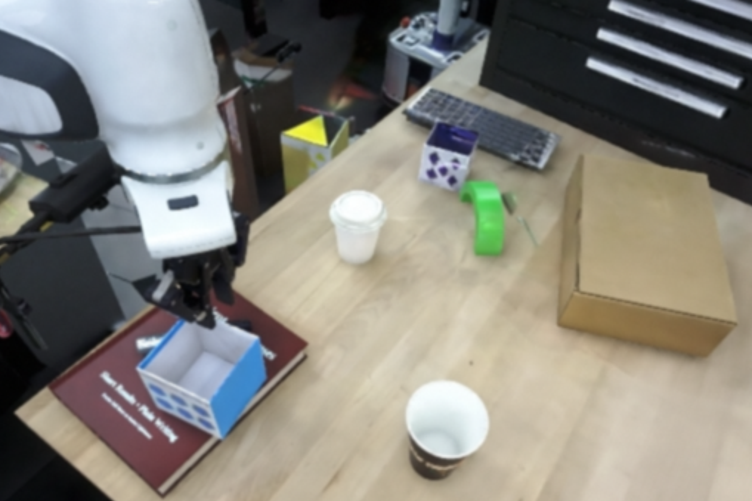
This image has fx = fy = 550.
A grasp on the paper cup at (441, 420) requires a jaw opening of about 110 millimetres.
The straight-line distance between the paper cup at (441, 420) and the brown cardboard box at (640, 244) is 405 millimetres.
Seen from the camera, of the brown cardboard box at (640, 244) and the paper cup at (441, 420) the further one is the brown cardboard box.
